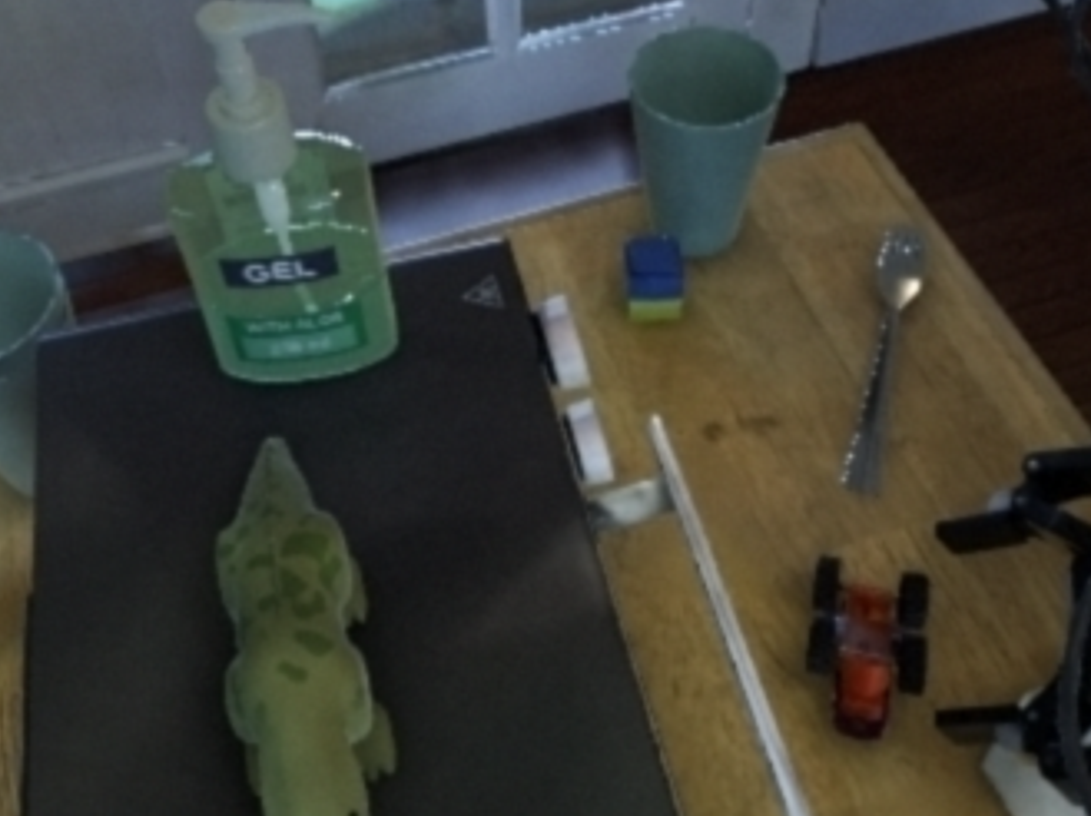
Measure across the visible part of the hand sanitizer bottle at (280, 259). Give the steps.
Actual span ~ 6.9 cm
Opposite edges: (192, 275), (380, 242)
Apparent span = sqrt((380 - 192)**2 + (275 - 242)**2) = 191 px
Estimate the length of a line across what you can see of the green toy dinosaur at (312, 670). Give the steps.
Actual span ~ 4.3 cm
Opposite edges: (225, 687), (364, 661)
Apparent span = sqrt((364 - 225)**2 + (687 - 661)**2) = 141 px
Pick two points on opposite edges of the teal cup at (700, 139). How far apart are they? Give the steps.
Actual span ~ 7.8 cm
Opposite edges: (634, 117), (759, 159)
Apparent span = sqrt((759 - 634)**2 + (159 - 117)**2) = 132 px
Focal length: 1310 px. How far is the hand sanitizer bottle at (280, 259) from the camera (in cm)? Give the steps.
Depth = focal length * actual span / apparent span = 1310 * 6.9 / 191 = 47.3 cm
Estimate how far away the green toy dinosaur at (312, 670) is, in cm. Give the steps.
Depth = focal length * actual span / apparent span = 1310 * 4.3 / 141 = 40.0 cm
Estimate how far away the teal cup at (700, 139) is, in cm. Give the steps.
Depth = focal length * actual span / apparent span = 1310 * 7.8 / 132 = 77.4 cm
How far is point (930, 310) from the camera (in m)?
0.788
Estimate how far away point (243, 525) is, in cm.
42.5
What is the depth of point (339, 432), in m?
0.507
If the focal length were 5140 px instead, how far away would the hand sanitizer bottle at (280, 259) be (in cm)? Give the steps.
Depth = focal length * actual span / apparent span = 5140 * 6.9 / 191 = 185.7 cm
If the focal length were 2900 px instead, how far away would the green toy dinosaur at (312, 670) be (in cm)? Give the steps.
Depth = focal length * actual span / apparent span = 2900 * 4.3 / 141 = 88.4 cm
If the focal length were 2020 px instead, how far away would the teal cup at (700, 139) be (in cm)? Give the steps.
Depth = focal length * actual span / apparent span = 2020 * 7.8 / 132 = 119.4 cm
